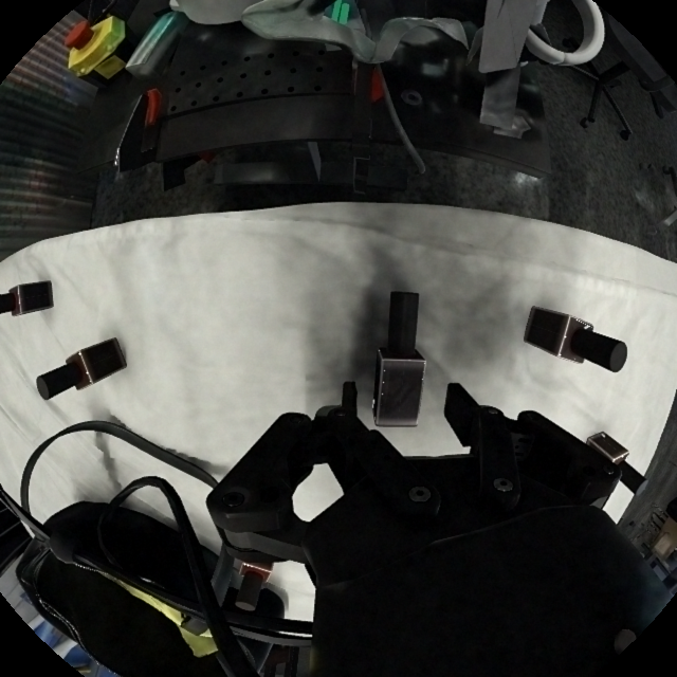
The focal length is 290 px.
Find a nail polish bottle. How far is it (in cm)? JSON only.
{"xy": [394, 409], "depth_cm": 16.6}
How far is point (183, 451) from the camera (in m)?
0.214
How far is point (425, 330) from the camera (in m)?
0.187
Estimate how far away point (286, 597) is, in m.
0.263
